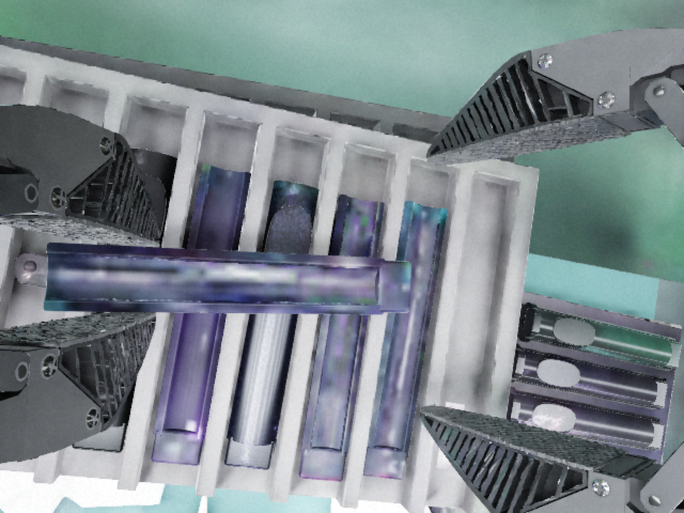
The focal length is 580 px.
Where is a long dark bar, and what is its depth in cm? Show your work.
Location: (166, 270)
Opposite edges: (47, 276), (410, 287)
Apparent size = sqrt((410 - 47)^2 + (287 - 276)^2) = 363 px
True size ≈ 12.9 cm
Distance from the camera = focal length * true size / apparent size = 580 * 12.9 / 363 = 20.6 cm
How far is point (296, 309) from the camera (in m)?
0.213
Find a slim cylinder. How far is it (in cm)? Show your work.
Location: (597, 339)
Opposite edges: (595, 354), (602, 321)
Apparent size = sqrt((602 - 595)^2 + (354 - 321)^2) = 34 px
True size ≈ 2.6 cm
Distance from the camera = focal length * true size / apparent size = 580 * 2.6 / 34 = 44.4 cm
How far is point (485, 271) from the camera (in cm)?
29.3
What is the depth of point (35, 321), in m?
0.245
